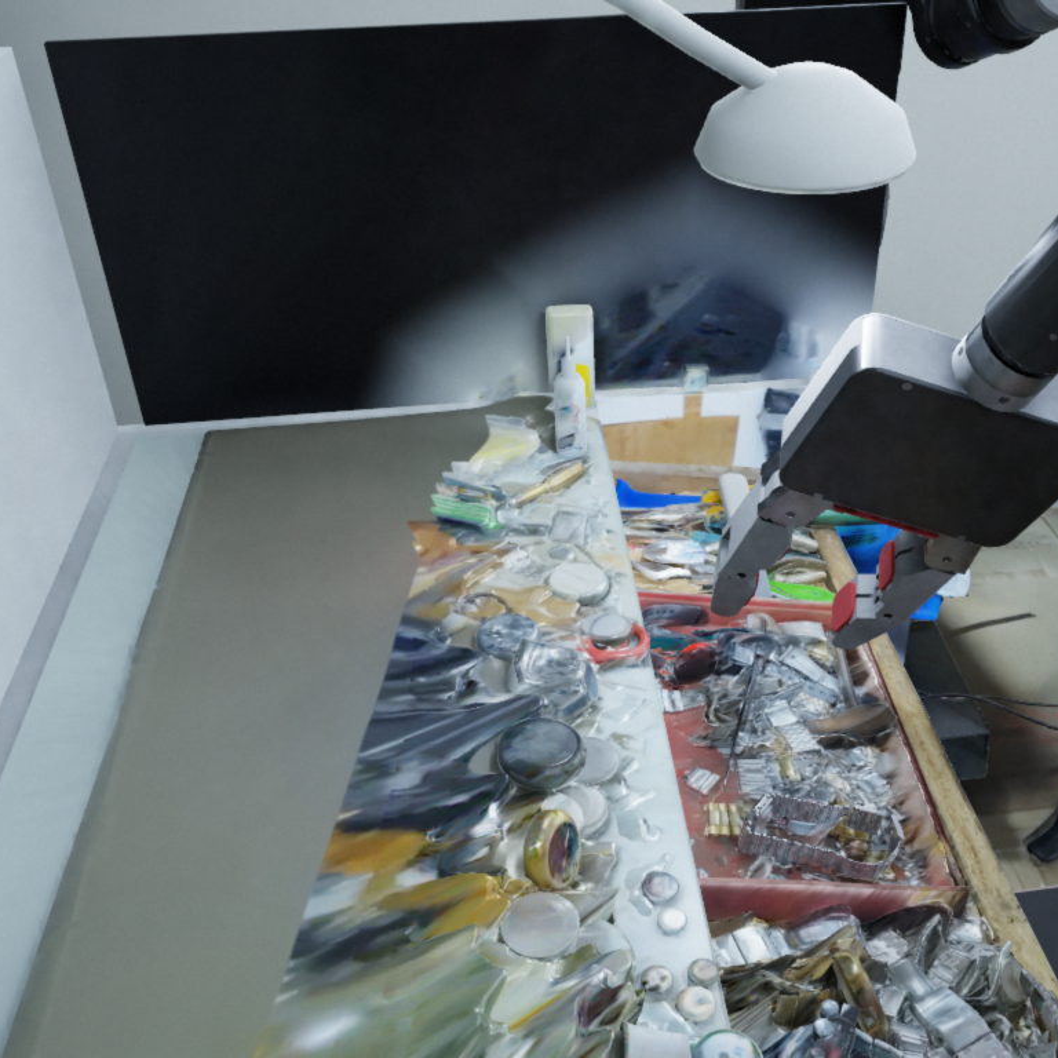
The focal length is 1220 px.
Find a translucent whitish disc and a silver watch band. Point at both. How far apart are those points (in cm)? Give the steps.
Translucent whitish disc: at (548, 922), depth ~ 62.2 cm
Silver watch band: at (762, 818), depth ~ 76.6 cm
Difference in the image plane ~ 12.8 cm
Depth difference = 76.6 - 62.2 = 14.4 cm
Straight-line distance = sqrt(difference in the image plane**2 + depth difference**2) = sqrt(12.8**2 + 14.4**2) = 19.3 cm
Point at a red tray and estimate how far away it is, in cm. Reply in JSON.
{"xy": [794, 904], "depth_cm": 73.9}
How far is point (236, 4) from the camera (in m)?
1.89
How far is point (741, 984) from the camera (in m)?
0.68
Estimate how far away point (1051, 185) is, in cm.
221.4
